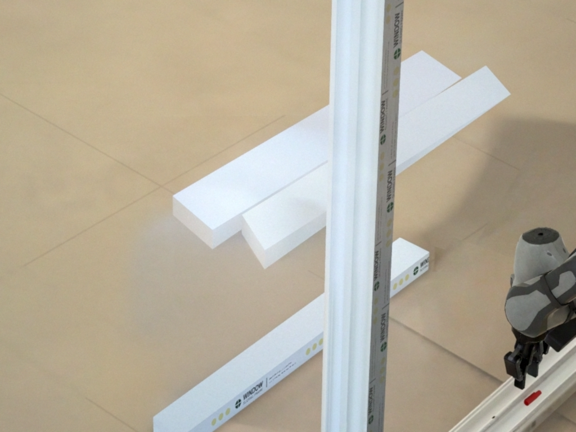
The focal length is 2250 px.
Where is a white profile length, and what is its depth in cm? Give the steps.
Position in the image: (295, 343)
Endpoints: (235, 357), (262, 394)
Apparent size = √((262 − 235)² + (394 − 357)²) = 46 px
True size ≈ 9.0 cm
Depth = focal length × true size ÷ apparent size = 2250 × 9.0 ÷ 46 = 440.2 cm
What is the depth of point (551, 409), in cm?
431.3
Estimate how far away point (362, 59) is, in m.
3.313
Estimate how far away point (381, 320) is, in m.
3.603
